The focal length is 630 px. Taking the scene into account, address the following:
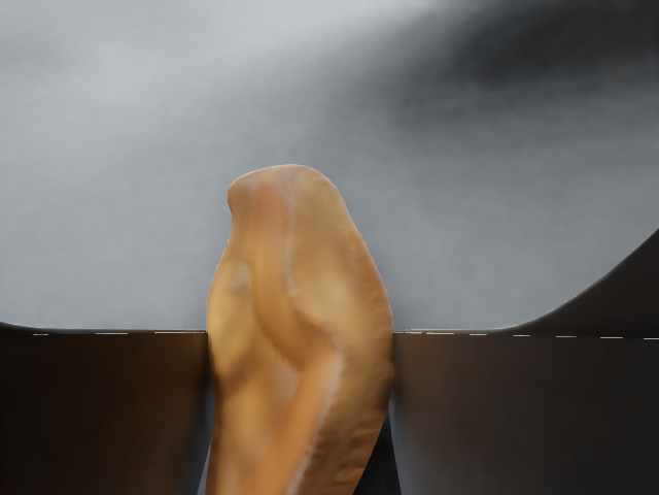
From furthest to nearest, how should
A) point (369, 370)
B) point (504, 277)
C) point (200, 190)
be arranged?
point (200, 190)
point (504, 277)
point (369, 370)

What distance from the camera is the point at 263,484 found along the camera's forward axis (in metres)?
0.084

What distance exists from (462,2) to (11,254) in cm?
14.5

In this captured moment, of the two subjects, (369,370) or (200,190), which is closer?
(369,370)

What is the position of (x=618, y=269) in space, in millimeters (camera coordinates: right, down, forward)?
(14, 1, 30)

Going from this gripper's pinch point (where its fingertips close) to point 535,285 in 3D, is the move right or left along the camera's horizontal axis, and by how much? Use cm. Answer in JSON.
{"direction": "right", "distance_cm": 4.9}

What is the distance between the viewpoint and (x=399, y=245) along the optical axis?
5.57 inches

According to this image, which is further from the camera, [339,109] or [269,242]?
[339,109]

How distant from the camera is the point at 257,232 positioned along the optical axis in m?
0.106

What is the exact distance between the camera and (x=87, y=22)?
0.660ft

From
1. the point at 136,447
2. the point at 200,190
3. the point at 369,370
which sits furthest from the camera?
the point at 200,190

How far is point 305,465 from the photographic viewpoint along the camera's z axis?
0.082 metres

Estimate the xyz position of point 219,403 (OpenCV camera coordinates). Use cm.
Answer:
(-1.7, 2.4, 9.7)

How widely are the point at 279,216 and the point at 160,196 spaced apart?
0.060 m

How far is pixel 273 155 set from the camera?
16.1 centimetres

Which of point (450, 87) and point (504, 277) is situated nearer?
point (504, 277)

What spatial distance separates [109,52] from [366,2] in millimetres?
80

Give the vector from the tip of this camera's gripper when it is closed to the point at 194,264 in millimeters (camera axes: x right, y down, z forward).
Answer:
(-25, -15, 31)

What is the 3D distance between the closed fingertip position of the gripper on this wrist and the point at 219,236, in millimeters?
46

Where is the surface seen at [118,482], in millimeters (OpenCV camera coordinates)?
(-21, 23, 63)

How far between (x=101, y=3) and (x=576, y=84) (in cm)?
15.0

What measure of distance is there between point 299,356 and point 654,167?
0.104 metres

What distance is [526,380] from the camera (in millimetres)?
40

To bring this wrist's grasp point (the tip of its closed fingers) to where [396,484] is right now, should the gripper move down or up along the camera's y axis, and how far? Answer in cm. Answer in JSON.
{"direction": "down", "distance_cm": 2.3}

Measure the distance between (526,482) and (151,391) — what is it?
0.046m

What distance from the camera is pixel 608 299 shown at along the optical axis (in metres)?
0.031

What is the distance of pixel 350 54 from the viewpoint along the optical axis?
18.2cm
